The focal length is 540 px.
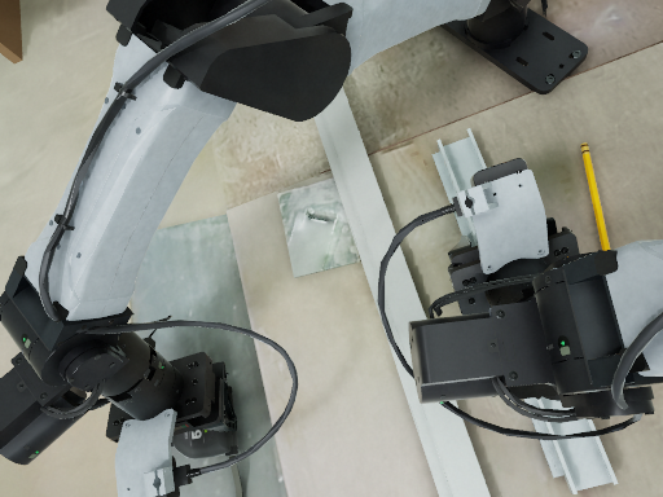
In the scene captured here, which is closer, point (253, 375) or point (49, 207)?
point (253, 375)

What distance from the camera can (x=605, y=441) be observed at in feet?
1.547

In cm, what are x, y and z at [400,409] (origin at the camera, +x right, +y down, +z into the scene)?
(6.7, 15.5, 52.0)

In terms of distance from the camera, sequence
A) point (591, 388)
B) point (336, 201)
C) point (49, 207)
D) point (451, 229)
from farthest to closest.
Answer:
1. point (49, 207)
2. point (336, 201)
3. point (451, 229)
4. point (591, 388)

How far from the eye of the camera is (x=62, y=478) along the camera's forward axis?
63.5 centimetres

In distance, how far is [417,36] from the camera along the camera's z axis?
64.6 cm

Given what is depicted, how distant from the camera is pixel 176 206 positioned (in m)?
0.704

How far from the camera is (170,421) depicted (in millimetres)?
482

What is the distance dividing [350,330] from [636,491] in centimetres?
28.4

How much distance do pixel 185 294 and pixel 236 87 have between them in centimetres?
40.4

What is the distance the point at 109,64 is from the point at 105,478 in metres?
0.572

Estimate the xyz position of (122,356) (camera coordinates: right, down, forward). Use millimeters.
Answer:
(-157, 81, 406)

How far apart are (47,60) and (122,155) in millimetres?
652

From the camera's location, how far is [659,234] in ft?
1.666

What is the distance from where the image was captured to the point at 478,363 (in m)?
0.331

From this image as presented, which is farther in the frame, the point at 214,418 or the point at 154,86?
the point at 214,418

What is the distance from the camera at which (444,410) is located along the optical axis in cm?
49.3

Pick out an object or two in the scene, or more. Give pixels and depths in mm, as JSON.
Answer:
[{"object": "yellow pencil", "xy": [601, 224], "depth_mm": 516}]
